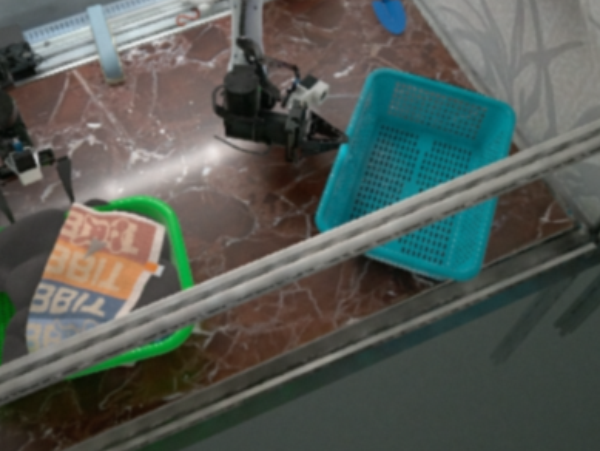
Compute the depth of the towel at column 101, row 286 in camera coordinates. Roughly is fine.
It's about 110 centimeters away.
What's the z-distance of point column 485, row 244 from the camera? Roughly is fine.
I'd estimate 113 centimeters.
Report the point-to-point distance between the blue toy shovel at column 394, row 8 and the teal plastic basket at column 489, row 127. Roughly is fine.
Around 36 centimeters, point to point.
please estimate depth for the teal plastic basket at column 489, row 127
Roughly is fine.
Looks like 130 centimeters.
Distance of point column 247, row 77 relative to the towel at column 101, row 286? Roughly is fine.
approx 40 centimeters
